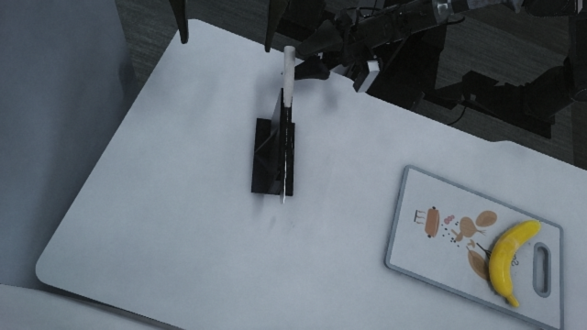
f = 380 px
Prompt: As seen in the photo, which lies farther from the camera: the surface at (368, 191) or the surface at (288, 297)? Answer in a sentence.
Response: Of the two, the surface at (368, 191) and the surface at (288, 297), the farther is the surface at (368, 191).

Prompt: Now determine: the black stand near (269, 179) or the surface at (405, 154), which is farther from the camera? Answer in a sentence.
Response: Checking the black stand near (269, 179) against the surface at (405, 154), the farther from the camera turns out to be the surface at (405, 154).

Prompt: Out of the surface at (183, 285) and the yellow banana near (504, 247), which one is the farther away? Answer in a sentence.
Response: Seen from the camera, of the surface at (183, 285) and the yellow banana near (504, 247) the further one is the yellow banana near (504, 247).

Prompt: Range to the surface at (380, 236)? [centimeters] Answer in a sentence.
Response: The distance between the lens and the surface at (380, 236) is 71.8 cm.

